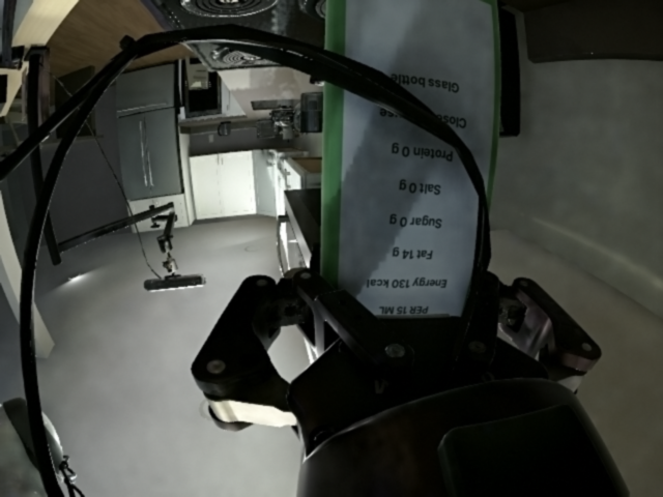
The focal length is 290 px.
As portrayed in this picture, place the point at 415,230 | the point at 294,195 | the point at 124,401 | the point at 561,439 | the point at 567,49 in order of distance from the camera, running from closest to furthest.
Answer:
the point at 561,439 → the point at 415,230 → the point at 567,49 → the point at 294,195 → the point at 124,401

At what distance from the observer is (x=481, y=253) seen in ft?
0.223

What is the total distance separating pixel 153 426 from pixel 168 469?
0.930 feet

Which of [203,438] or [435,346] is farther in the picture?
[203,438]

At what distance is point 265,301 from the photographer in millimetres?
108

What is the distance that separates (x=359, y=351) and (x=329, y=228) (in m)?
0.049

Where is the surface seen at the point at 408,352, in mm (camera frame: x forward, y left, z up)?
(74, -21, -29)

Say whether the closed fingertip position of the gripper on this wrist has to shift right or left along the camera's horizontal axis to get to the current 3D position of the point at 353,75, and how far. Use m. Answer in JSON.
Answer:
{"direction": "left", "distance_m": 0.026}

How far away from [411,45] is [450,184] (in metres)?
0.054

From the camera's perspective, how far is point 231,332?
8.6cm

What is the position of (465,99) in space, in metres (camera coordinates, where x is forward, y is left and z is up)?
(0.087, -0.049, 0.054)

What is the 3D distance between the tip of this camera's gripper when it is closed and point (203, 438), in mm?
1427

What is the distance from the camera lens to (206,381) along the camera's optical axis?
0.067 meters

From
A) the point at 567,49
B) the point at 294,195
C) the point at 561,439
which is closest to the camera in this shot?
the point at 561,439

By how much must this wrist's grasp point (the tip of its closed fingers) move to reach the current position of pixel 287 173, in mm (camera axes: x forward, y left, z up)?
(1420, 283, 432)

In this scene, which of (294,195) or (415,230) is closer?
(415,230)

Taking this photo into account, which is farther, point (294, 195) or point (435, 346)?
point (294, 195)

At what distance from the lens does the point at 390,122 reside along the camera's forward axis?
9.2cm

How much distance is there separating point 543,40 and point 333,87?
528 millimetres

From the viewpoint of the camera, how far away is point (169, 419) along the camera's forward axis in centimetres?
113.3

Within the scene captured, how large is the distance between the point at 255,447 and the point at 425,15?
1.450 meters

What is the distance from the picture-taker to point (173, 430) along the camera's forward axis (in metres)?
1.080

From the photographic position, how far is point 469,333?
0.080m

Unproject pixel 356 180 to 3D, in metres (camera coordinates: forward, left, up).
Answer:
(0.100, -0.009, 0.024)

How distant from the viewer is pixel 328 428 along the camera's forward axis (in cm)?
6.0

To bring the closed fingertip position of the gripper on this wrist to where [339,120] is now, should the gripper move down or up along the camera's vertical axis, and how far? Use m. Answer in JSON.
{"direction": "up", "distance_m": 0.047}

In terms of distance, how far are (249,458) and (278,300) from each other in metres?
1.319
